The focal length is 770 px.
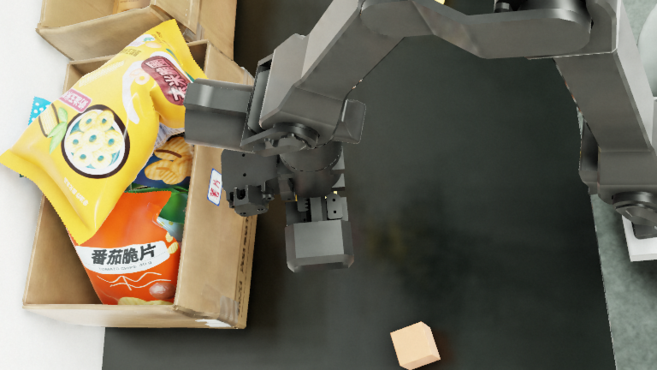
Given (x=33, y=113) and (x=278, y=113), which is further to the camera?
(x=33, y=113)

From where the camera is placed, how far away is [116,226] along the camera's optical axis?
833 mm

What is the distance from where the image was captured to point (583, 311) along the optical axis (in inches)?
29.96

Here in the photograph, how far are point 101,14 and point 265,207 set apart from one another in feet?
1.62

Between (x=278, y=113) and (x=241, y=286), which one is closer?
(x=278, y=113)

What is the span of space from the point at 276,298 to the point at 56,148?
294 millimetres

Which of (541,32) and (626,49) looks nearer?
(541,32)

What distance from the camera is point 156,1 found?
0.88 metres

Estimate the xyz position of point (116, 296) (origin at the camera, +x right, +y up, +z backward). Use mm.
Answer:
(-236, -125, -863)

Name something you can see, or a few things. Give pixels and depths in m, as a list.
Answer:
- orange cube (413, 339): 0.779 m
- large chips bag (133, 123): 0.775 m

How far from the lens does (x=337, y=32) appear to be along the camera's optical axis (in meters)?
0.45

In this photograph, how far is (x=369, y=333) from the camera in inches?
32.92

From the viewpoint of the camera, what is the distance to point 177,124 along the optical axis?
81.3 centimetres

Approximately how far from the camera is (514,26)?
0.36 metres

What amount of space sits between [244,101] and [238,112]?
0.034 ft

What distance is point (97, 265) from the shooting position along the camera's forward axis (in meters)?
0.83

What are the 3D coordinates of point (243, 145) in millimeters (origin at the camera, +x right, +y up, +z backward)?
(-67, 31, -610)

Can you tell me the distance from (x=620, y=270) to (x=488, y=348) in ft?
2.42
